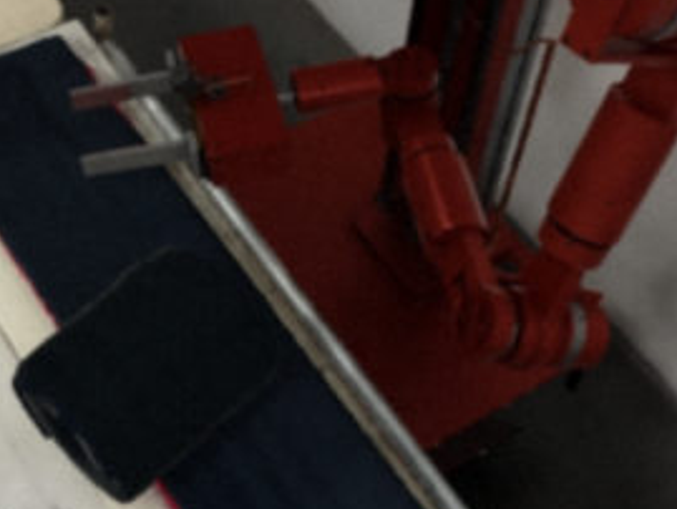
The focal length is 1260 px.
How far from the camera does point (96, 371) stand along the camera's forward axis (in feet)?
2.994

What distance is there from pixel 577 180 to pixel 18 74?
1.898 feet

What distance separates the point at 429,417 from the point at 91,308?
31.77 inches

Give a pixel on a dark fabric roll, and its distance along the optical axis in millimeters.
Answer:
(114, 364), 917 millimeters

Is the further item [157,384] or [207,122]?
[207,122]

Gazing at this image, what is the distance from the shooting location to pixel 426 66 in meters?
1.173

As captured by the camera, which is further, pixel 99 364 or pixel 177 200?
pixel 177 200

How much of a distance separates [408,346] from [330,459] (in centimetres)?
73.2

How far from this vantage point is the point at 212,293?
960 millimetres

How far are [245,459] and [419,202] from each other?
276mm

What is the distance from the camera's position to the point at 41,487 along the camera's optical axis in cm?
101.6

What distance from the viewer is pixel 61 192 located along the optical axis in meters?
1.162

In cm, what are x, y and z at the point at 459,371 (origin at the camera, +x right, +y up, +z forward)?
(16.6, -16.1, 173.3)

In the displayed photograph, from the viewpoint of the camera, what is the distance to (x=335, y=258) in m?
1.828

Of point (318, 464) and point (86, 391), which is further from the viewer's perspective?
point (318, 464)

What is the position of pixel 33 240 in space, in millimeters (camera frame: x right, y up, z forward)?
(-273, 12, 1129)

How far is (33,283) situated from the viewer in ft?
3.624

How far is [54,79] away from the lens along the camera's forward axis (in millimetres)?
1259
